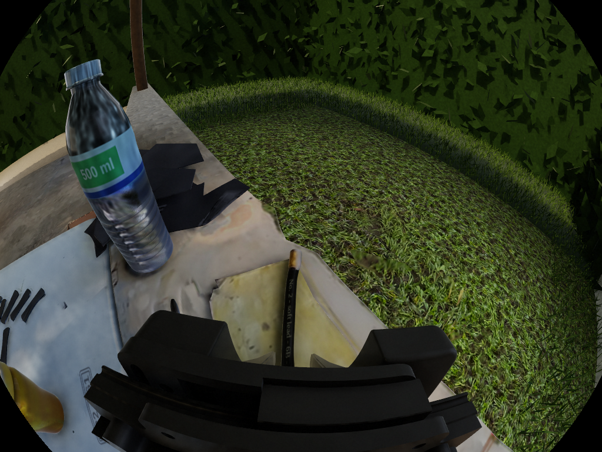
(1) Need the closer of the surface at (432, 233) and the black pencil located at (296, 259) to the camera.
Solution: the black pencil located at (296, 259)
(2) Can you see whether the surface at (120, 193) or the surface at (417, 212) is farther from the camera?
Solution: the surface at (417, 212)
(3) What distance separates the surface at (340, 216) from the camera, in centimetres?
Solution: around 149.0 centimetres
(4) Range to the surface at (148, 356), in centimetres?
Solution: around 3.2 centimetres
(5) The surface at (448, 238) and the surface at (70, 248): which one is nearer to the camera?
Solution: the surface at (70, 248)
(6) So how far is the black pencil located at (296, 259) from the surface at (448, 238), in centimetres?
Solution: around 155.8 centimetres
